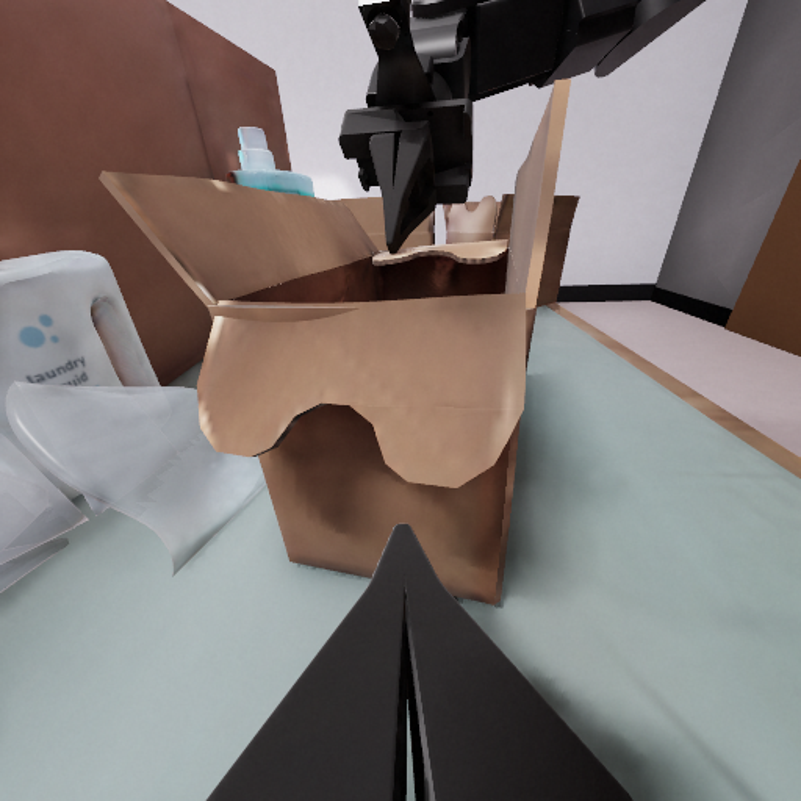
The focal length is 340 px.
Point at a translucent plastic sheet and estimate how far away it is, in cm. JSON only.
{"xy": [161, 445], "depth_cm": 22.1}
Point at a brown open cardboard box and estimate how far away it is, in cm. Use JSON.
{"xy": [321, 330], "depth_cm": 11.1}
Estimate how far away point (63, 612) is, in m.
0.171
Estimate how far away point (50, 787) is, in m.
0.118
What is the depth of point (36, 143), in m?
0.272
